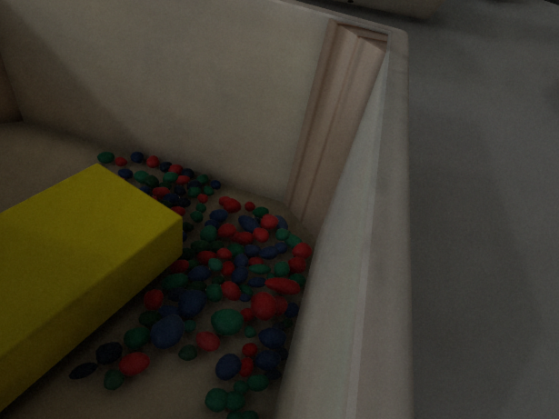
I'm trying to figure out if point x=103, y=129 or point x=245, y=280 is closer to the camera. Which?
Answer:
point x=245, y=280
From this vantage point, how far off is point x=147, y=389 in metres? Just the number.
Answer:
0.078
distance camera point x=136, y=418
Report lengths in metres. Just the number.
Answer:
0.073
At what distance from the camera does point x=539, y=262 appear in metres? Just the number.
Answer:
0.136
